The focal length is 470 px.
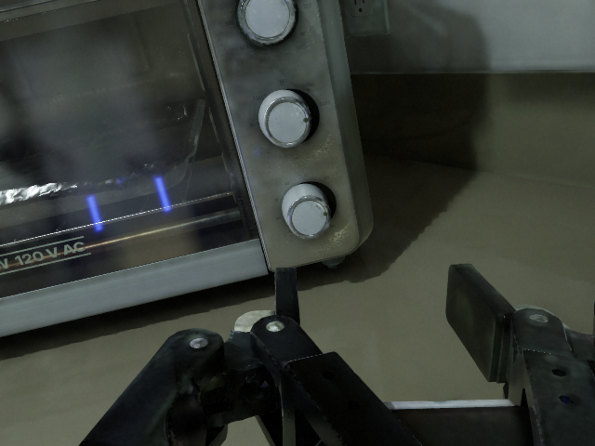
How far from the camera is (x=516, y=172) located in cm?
48.5

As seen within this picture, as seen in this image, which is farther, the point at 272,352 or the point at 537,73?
the point at 537,73

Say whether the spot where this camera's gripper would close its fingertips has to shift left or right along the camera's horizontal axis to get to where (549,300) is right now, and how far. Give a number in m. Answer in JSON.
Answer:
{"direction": "right", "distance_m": 0.144}

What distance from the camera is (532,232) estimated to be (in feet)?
1.285

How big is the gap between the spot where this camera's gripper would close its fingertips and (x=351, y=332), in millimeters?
168

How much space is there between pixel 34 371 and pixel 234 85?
26.4cm

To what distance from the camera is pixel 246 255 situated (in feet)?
1.168

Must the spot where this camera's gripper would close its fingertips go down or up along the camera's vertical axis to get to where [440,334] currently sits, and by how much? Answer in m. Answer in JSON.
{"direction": "down", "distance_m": 0.050}

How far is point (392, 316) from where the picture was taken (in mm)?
334

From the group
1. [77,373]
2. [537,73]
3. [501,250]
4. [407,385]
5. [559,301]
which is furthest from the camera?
[537,73]

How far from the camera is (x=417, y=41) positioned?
0.516 m

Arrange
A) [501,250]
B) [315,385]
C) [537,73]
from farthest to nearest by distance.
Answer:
[537,73] → [501,250] → [315,385]

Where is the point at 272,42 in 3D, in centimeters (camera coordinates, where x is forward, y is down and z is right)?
(28.1, -10.8, -1.5)

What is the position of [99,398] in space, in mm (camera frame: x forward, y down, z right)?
(320, 119, -135)

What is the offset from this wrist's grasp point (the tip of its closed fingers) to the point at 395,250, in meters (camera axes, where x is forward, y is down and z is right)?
(0.241, 0.001, 0.059)

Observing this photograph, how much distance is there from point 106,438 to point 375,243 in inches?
14.17

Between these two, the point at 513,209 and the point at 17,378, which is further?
the point at 513,209

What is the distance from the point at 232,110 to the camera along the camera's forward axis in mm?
313

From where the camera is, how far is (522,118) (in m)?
0.455

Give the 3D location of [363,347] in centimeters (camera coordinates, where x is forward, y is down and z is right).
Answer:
(31.2, 8.3, 4.3)

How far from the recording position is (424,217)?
0.450 m

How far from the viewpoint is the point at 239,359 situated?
11.5 centimetres

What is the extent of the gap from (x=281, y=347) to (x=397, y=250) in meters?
0.314

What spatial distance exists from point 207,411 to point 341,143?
0.242m

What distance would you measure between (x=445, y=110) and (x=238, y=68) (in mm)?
292

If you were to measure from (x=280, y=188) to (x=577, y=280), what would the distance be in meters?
0.218
